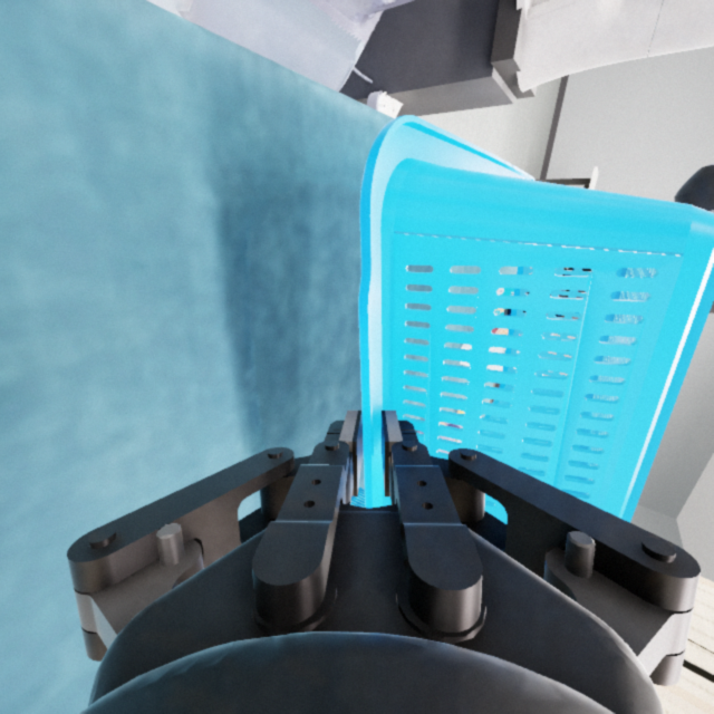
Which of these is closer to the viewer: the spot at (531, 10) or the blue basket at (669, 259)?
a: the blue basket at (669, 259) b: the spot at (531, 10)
a

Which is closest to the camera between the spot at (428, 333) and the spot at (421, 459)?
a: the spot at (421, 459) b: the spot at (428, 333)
a

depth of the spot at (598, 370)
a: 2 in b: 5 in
b

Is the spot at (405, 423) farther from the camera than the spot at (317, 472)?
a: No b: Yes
b

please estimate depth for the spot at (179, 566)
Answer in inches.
3 in

